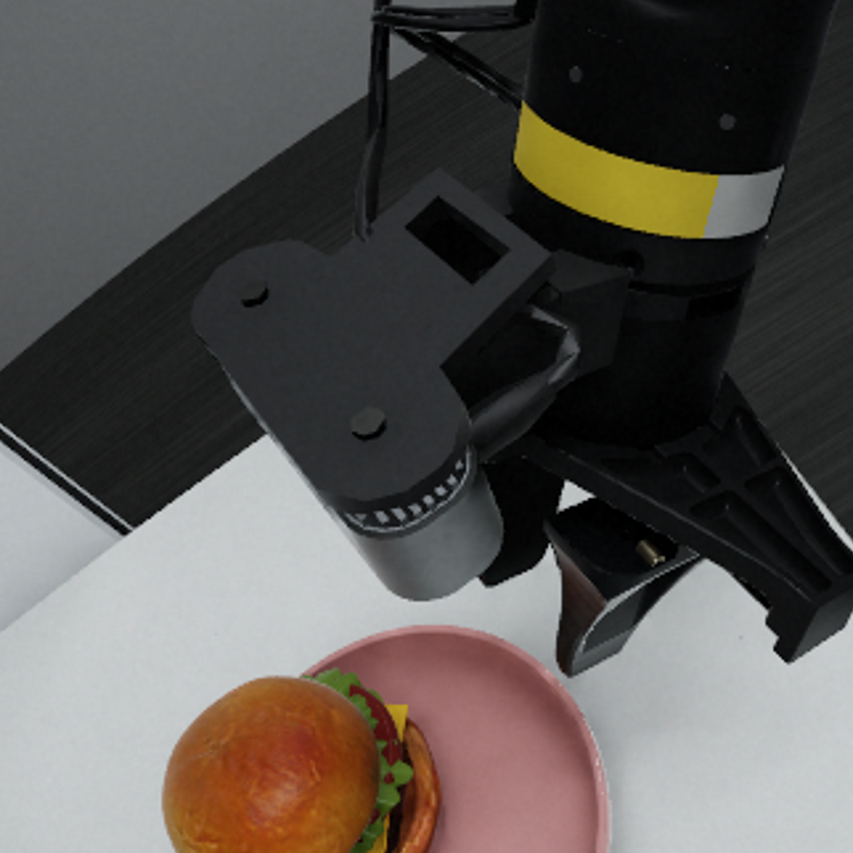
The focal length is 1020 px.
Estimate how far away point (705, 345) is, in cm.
21.0
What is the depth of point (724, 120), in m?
0.167
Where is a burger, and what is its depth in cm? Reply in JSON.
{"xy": [332, 846], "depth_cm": 39.2}
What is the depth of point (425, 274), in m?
0.179
